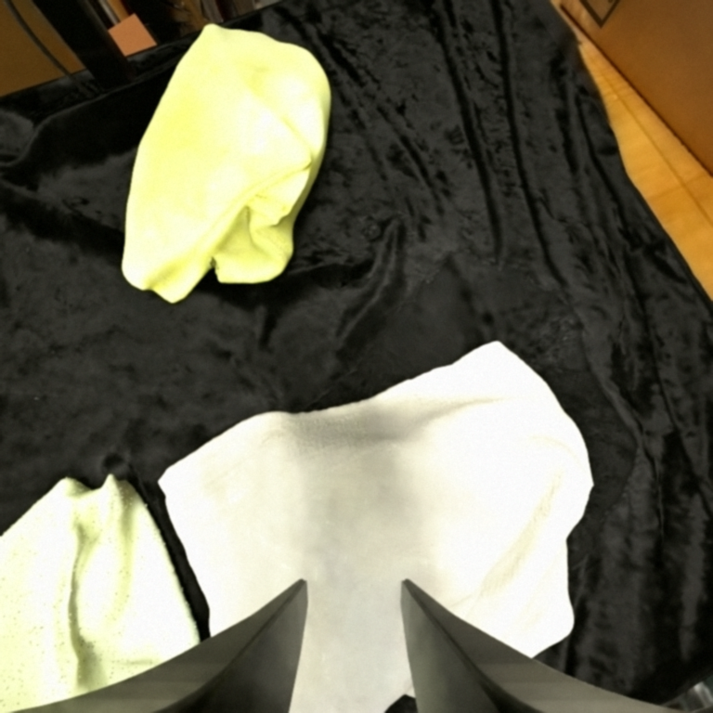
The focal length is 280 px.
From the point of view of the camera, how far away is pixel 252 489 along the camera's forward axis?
184mm

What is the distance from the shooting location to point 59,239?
0.707 feet

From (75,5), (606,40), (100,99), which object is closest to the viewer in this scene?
(75,5)

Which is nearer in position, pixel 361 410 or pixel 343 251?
pixel 361 410

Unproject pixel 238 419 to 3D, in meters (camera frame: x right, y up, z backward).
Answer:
(-0.084, -0.045, -0.200)

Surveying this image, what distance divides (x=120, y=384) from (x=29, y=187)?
180mm

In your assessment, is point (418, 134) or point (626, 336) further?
point (418, 134)

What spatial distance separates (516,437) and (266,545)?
0.17 metres

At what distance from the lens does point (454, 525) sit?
15.8 cm

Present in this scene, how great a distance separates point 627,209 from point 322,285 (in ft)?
0.83

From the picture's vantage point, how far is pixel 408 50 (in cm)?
24.4

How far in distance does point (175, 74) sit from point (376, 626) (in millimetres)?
378

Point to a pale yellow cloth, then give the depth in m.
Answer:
[274, 100], 0.196 m

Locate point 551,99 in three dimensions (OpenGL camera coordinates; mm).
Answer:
(167, 219, -239)

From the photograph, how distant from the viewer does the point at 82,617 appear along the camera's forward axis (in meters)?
0.16

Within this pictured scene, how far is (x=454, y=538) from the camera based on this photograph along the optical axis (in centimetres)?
15.7

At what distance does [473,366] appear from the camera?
7.79 inches

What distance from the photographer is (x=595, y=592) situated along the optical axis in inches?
7.27
